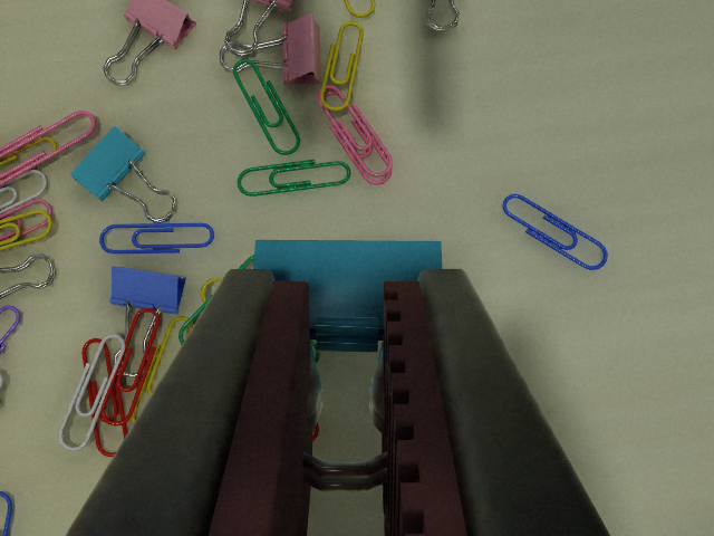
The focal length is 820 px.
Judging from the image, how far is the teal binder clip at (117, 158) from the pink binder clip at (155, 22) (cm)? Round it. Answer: roughly 5 cm
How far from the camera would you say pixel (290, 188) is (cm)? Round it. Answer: Approximately 24 cm.
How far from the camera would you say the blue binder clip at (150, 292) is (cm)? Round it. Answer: About 23 cm from the camera.
